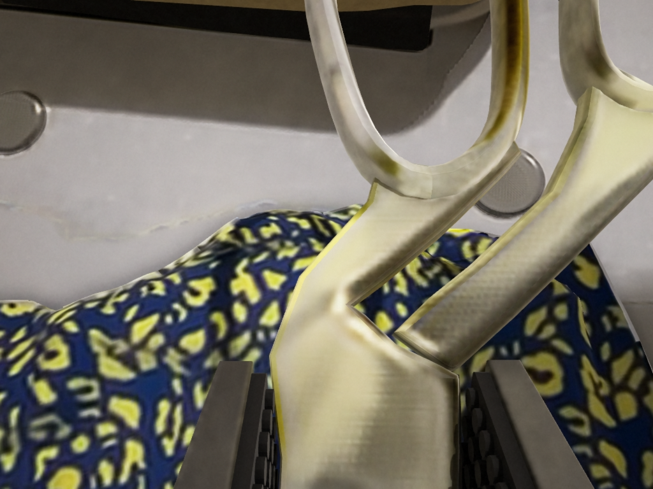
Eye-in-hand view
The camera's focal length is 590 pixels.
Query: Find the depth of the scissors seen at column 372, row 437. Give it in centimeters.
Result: Approximately 7.8 centimeters.
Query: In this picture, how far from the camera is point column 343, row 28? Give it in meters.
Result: Approximately 0.235 meters.
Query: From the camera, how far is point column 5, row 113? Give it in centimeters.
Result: Approximately 22.1 centimeters.
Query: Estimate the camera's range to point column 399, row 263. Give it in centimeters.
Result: Approximately 8.5 centimeters.
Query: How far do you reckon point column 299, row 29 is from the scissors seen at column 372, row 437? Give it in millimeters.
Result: Approximately 197 millimeters.
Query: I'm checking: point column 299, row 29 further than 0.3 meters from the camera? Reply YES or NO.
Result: NO.
